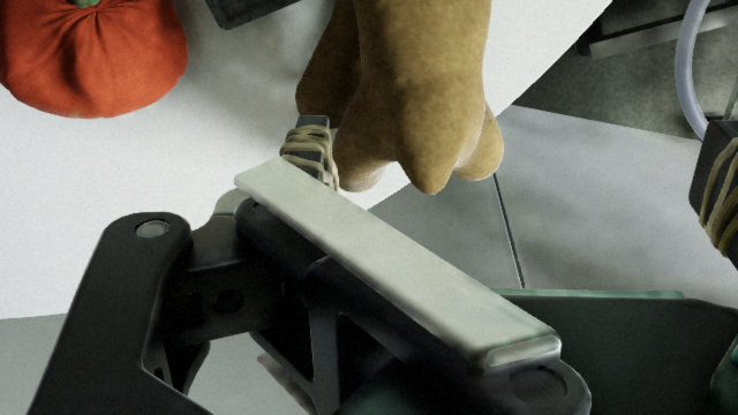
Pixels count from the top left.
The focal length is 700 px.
- How far does the point at (351,157) lie from the point of view of this shot?
(A) 9.4 centimeters (B) 16.1 centimeters (C) 27.3 centimeters
- (C)
- Distance of the point at (401,329) from the lens?
(A) 1.6 centimeters (B) 2.8 centimeters (C) 8.6 centimeters (D) 4.9 centimeters
- (C)
- The point at (240,300) or the point at (611,246): which one is farther away from the camera?
(A) the point at (611,246) (B) the point at (240,300)
- (A)
- Find how much deeper the point at (649,80) is than the point at (671,250) in this image.
(A) 35.9 centimeters (B) 72.1 centimeters
- (A)
- Does the point at (394,65) lie beyond 50 centimeters of the camera?
(A) No (B) Yes
- (A)
- Can you measure the point at (401,329) to the point at (240,300)?
(A) 4.4 centimeters (B) 2.4 centimeters
- (A)
